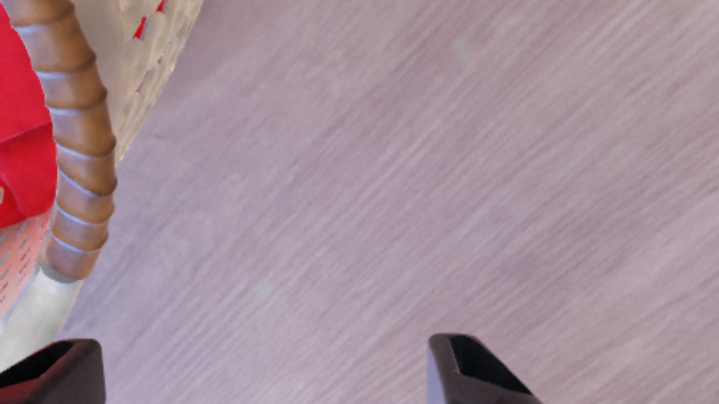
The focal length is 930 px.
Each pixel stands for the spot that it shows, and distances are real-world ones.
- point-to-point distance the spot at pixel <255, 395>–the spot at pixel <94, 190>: 25 cm.
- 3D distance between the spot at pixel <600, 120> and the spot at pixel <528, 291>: 7 cm.
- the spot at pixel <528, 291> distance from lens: 35 cm.
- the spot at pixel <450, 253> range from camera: 34 cm.
